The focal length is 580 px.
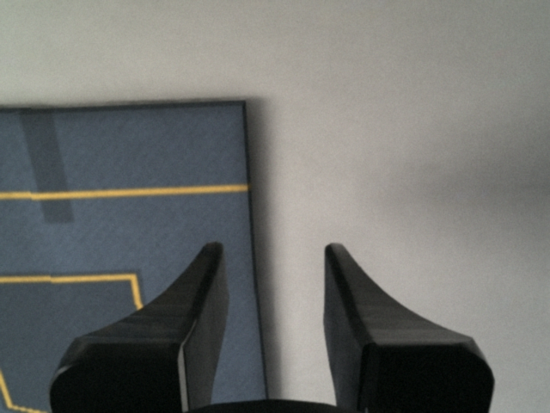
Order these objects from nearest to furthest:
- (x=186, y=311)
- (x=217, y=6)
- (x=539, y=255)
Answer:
(x=186, y=311)
(x=217, y=6)
(x=539, y=255)

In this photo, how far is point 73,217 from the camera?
204mm

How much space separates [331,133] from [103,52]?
0.256ft

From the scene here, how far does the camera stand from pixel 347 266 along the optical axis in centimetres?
15.1

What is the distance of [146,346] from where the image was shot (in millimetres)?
102

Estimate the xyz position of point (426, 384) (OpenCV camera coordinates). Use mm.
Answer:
(27, 32, 105)

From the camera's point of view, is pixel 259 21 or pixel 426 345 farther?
pixel 259 21

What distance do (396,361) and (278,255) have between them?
0.117 metres

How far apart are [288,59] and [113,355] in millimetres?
117

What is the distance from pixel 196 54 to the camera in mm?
185

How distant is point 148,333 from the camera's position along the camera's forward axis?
0.365 ft

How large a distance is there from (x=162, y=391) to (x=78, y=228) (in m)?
0.118

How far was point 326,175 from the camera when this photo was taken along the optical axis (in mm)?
204

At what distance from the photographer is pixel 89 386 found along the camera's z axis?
102mm

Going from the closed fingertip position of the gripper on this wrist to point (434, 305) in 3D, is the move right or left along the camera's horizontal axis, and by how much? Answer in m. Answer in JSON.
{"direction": "right", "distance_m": 0.063}

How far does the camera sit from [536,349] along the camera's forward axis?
0.784 feet

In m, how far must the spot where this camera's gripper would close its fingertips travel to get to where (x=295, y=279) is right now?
0.049

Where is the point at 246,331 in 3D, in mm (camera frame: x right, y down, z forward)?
(-11, 49, 227)

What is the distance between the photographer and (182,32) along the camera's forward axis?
0.182 metres

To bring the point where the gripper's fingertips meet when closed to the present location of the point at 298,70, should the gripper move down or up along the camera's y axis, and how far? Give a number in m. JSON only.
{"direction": "up", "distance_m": 0.065}

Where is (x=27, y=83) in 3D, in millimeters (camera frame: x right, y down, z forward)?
(-80, -39, 188)

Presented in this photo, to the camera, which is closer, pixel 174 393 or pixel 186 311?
pixel 174 393

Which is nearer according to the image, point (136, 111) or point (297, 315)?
point (136, 111)

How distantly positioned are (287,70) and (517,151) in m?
0.084

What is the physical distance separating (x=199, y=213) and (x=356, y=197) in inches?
2.19

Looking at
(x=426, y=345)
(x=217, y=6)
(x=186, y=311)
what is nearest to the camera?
(x=426, y=345)

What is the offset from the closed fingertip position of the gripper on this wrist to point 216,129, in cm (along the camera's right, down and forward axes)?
(-1.9, -4.6, 1.6)
